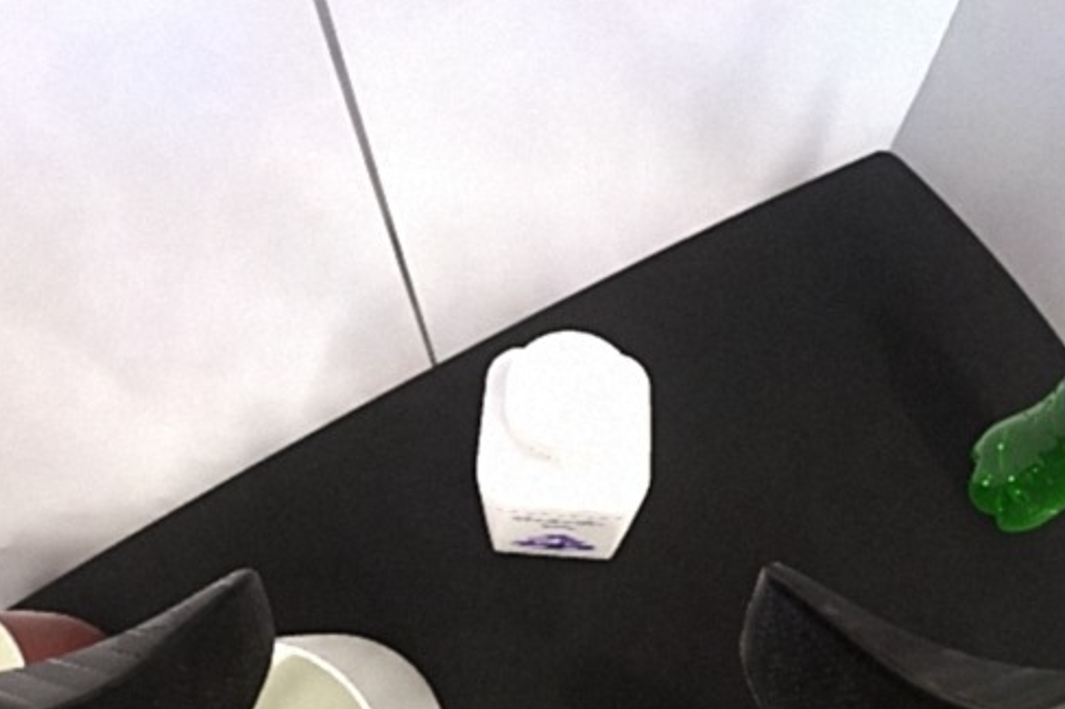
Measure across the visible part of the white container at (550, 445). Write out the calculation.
Actual size: about 5.4 cm
Endpoints: (480, 445), (647, 445)
Apparent size = 647 - 480 = 167 px
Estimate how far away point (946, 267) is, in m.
0.322
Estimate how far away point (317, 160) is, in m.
0.177
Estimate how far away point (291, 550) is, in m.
0.289
